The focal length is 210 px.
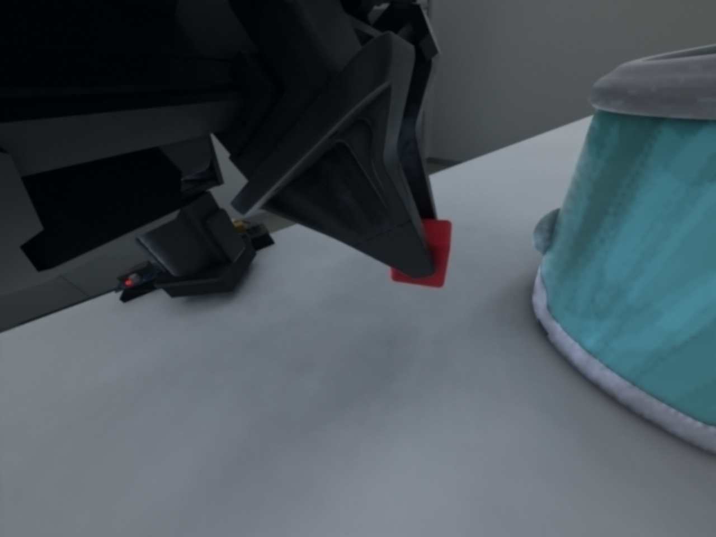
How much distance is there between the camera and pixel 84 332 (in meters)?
0.190

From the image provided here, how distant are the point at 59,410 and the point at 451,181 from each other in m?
0.469

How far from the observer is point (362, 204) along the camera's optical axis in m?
0.073

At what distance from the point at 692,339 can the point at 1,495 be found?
0.306 metres

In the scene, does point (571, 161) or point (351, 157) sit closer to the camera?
point (351, 157)

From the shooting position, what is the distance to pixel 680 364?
0.244ft

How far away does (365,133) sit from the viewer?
0.167ft

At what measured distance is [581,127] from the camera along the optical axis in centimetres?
49.2

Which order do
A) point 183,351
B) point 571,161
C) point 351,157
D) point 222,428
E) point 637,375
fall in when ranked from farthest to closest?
point 571,161 → point 183,351 → point 222,428 → point 637,375 → point 351,157

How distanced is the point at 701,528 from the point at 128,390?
278 millimetres

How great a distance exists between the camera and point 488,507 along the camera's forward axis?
81mm

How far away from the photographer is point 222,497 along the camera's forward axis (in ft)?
0.307

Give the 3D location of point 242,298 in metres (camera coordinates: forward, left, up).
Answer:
(0.194, 0.107, -0.028)

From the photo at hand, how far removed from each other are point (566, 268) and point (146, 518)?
22.6 cm

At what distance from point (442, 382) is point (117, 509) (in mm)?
164

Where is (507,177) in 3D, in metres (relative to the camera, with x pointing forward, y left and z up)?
(0.325, -0.232, 0.141)

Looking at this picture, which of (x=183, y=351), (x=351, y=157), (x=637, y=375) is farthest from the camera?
(x=183, y=351)

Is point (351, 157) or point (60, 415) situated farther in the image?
point (60, 415)

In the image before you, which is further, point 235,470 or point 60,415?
point 60,415

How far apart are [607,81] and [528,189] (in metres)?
0.252

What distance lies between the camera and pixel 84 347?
0.175m

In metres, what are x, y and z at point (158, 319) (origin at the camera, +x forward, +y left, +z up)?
(0.189, 0.180, -0.046)

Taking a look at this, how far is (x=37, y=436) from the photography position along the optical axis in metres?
0.125
